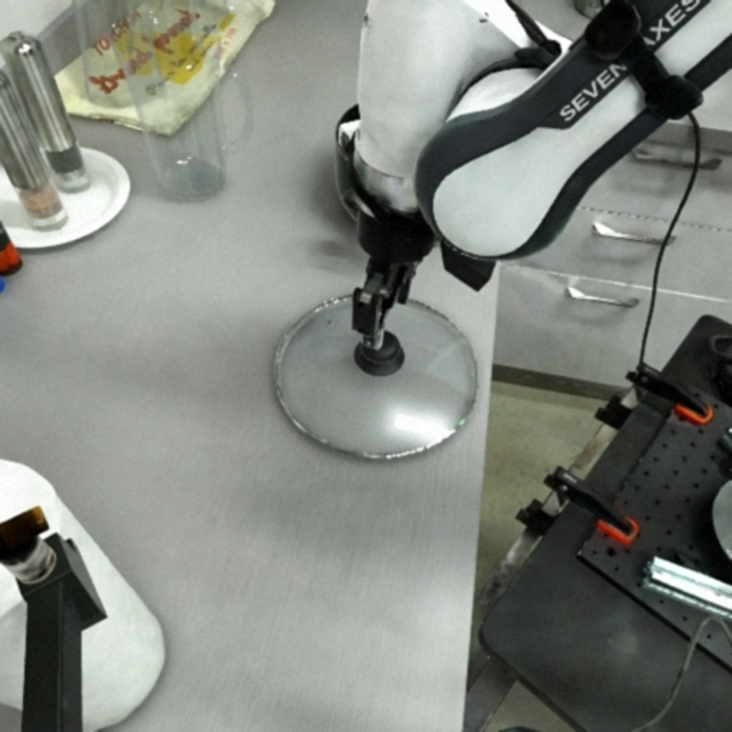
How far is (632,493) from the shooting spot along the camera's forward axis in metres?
0.70

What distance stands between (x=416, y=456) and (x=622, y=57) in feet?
1.53

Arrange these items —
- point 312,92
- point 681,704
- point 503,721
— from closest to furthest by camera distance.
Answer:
1. point 681,704
2. point 312,92
3. point 503,721

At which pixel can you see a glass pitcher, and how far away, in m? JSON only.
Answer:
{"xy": [190, 135], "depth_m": 0.829}

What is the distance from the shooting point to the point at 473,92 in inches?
15.49

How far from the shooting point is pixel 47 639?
23.7 centimetres

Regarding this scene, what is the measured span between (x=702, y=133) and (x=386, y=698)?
1.11 metres

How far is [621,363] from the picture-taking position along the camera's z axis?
1689mm

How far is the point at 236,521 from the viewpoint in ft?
2.06

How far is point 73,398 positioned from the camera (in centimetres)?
70.7

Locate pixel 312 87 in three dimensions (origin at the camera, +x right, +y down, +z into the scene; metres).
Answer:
(-0.099, -0.514, 1.136)

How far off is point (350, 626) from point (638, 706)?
0.28 m

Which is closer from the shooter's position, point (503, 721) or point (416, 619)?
point (416, 619)

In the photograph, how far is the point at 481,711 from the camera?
127.4cm

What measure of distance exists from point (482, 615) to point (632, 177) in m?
1.04

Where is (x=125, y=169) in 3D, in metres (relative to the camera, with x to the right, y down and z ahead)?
(-0.378, -0.308, 0.964)

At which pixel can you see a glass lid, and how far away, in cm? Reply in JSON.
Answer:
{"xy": [399, 388], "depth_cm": 70.3}

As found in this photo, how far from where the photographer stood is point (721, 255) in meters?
1.36

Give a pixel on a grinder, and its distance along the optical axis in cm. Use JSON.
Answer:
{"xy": [62, 163], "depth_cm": 87.6}

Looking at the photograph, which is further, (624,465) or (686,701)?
(624,465)
